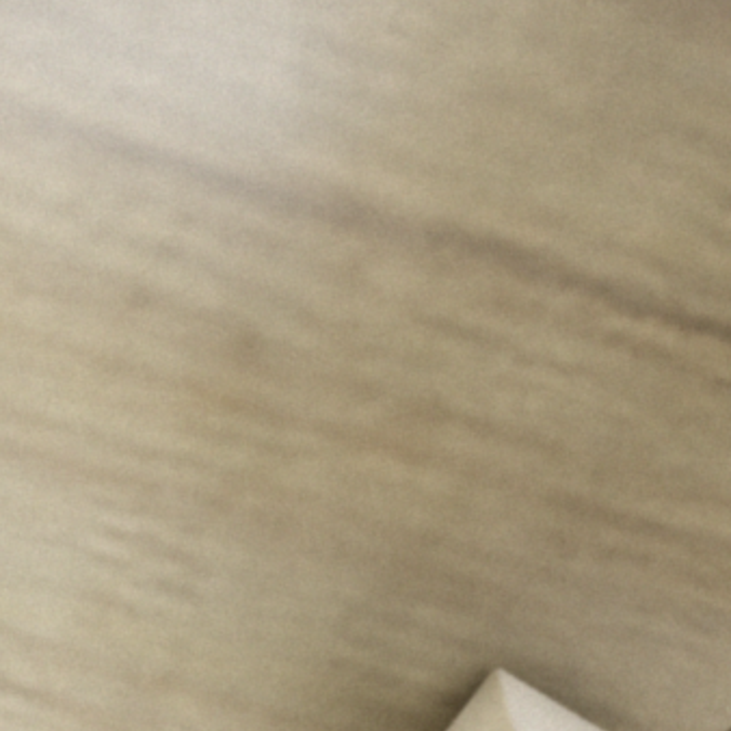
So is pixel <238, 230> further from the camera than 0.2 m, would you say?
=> No.
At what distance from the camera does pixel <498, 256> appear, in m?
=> Approx. 0.120 m.
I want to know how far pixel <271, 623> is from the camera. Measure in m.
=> Approx. 0.130 m.
